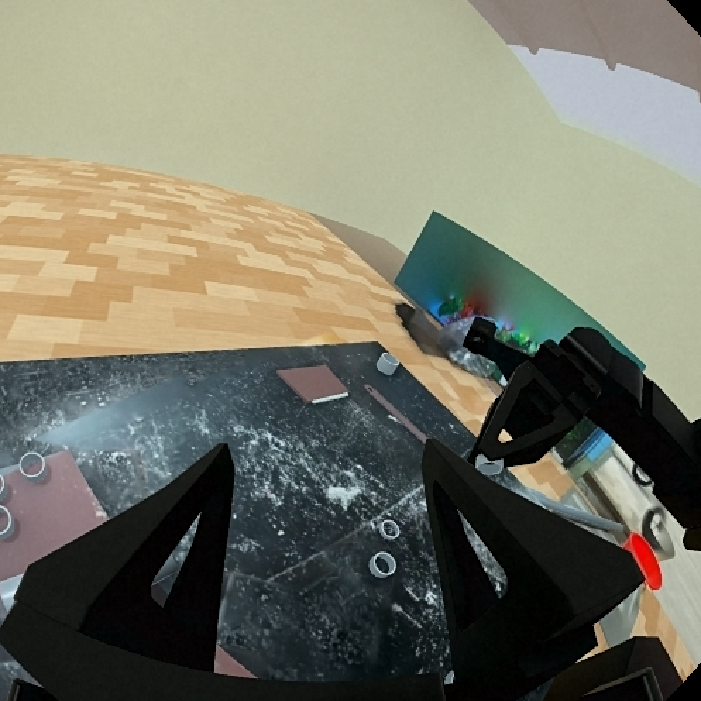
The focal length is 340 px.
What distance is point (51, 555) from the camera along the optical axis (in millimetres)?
35

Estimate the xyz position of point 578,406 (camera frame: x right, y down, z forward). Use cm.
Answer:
(17.4, 4.2, 21.2)

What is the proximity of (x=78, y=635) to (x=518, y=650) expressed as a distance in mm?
76

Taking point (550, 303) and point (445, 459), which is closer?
point (445, 459)

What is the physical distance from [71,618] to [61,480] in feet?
0.67

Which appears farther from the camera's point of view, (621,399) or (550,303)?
(550,303)

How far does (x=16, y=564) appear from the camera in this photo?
0.303 feet

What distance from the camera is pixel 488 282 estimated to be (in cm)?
136.8

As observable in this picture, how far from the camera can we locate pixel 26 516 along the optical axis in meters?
0.12

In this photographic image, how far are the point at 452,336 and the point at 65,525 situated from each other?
53.59 inches

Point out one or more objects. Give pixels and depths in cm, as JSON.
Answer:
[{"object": "reddish-brown rectangular plate", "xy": [311, 388], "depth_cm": 36.8}, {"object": "long grey pipe", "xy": [594, 518], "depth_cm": 77.5}]

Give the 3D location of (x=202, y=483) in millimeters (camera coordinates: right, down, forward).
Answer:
(-39, 35, 78)

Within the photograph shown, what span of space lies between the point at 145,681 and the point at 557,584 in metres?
0.06

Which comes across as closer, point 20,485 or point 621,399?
point 20,485

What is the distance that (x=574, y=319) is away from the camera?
41.92 inches

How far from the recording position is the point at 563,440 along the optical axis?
1058 mm

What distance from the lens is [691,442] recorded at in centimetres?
21.8

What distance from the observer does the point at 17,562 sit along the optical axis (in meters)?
0.09
